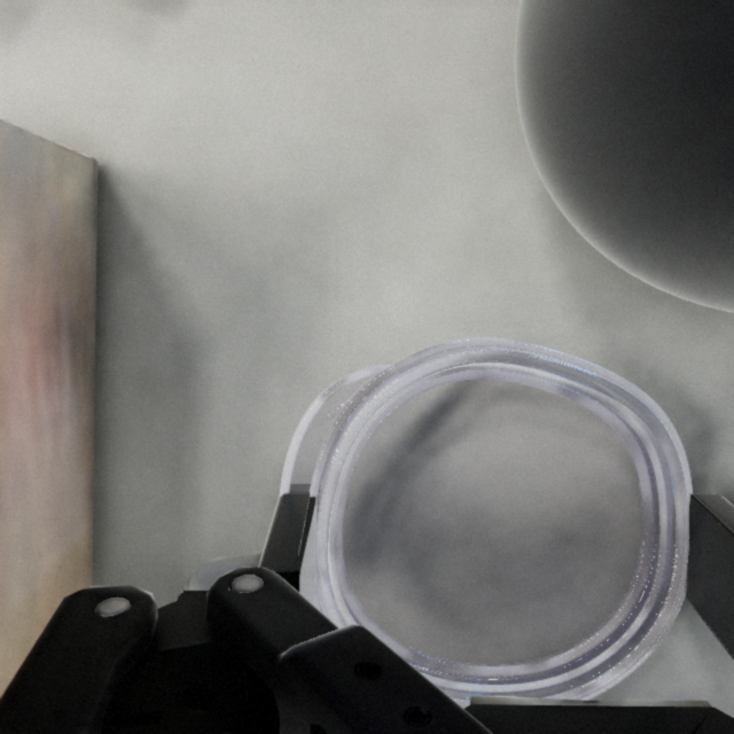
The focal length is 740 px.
* **distance from camera to point [158, 569]:** 6.9 in
* **distance from camera to point [228, 218]:** 6.5 in
* **distance from camera to point [288, 515]:** 5.4 in
* **distance from camera to point [670, 141]:** 3.1 in
* **distance from camera to point [336, 671]:** 3.3 in
